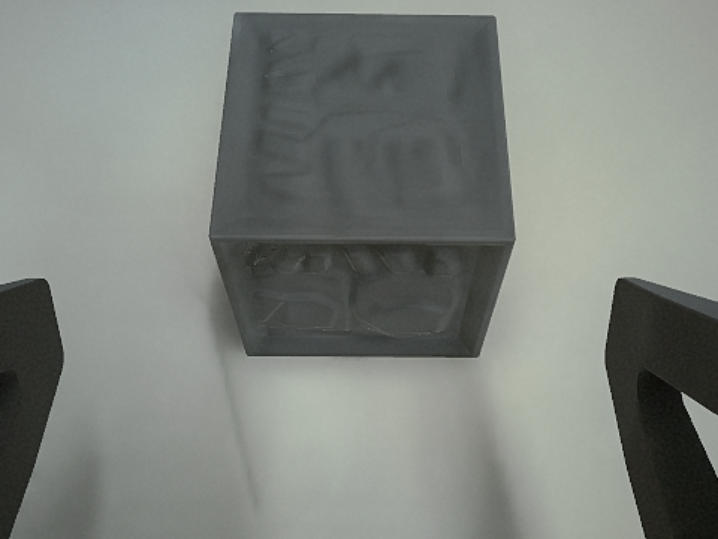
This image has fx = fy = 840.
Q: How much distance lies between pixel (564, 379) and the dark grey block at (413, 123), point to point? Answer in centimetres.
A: 7.1
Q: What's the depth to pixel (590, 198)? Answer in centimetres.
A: 21.3
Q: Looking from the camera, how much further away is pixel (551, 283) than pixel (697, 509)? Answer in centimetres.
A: 10.3
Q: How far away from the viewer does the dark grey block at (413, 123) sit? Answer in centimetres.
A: 15.8
